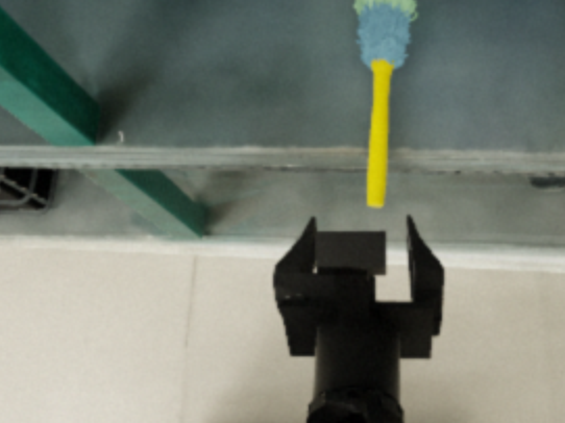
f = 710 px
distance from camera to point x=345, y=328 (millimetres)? Approx. 470 millimeters.
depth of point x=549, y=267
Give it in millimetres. Approx. 1162 millimeters.
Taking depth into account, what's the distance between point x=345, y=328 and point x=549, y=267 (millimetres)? Approx. 800 millimeters.
